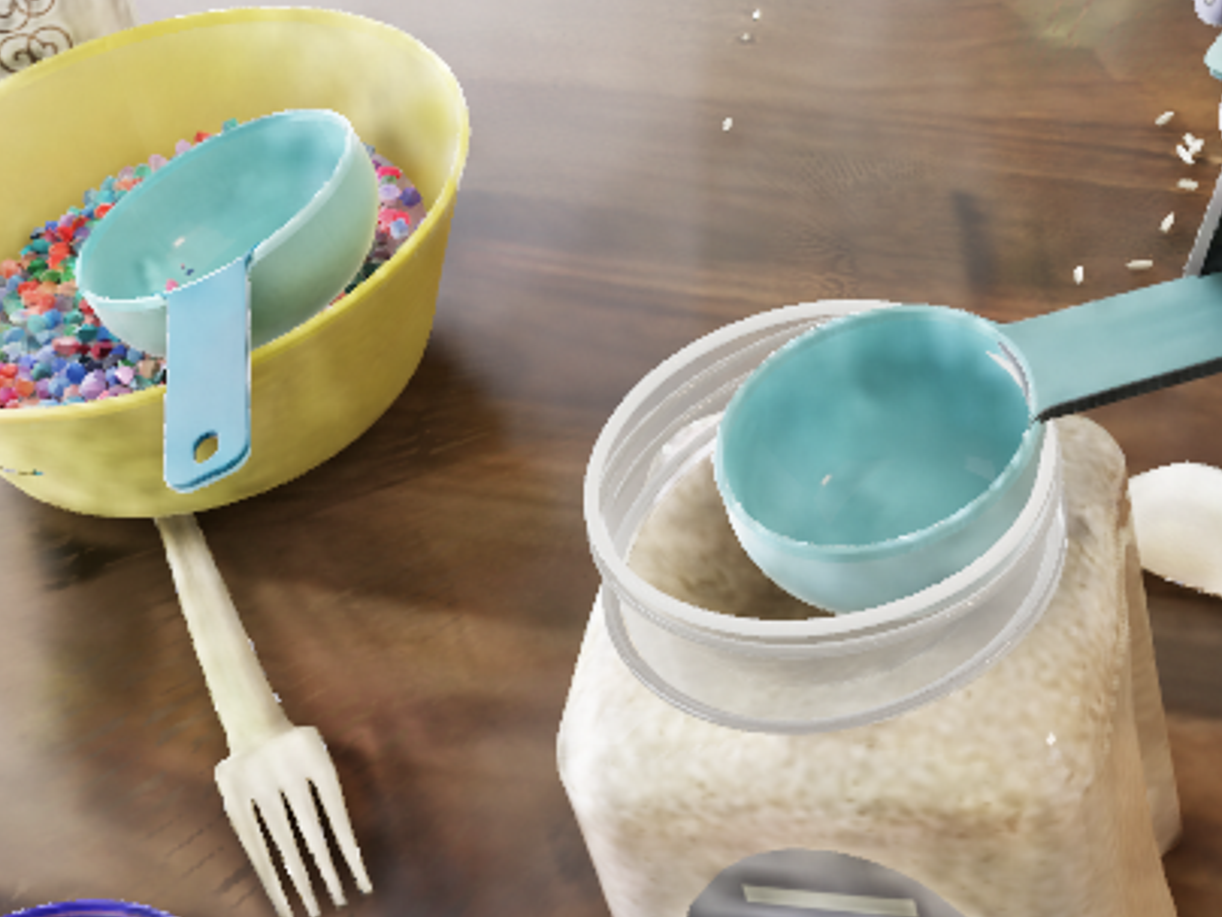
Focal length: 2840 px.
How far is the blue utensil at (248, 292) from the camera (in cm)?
72.3
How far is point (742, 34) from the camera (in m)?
0.877
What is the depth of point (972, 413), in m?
0.531
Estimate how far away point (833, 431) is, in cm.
53.6
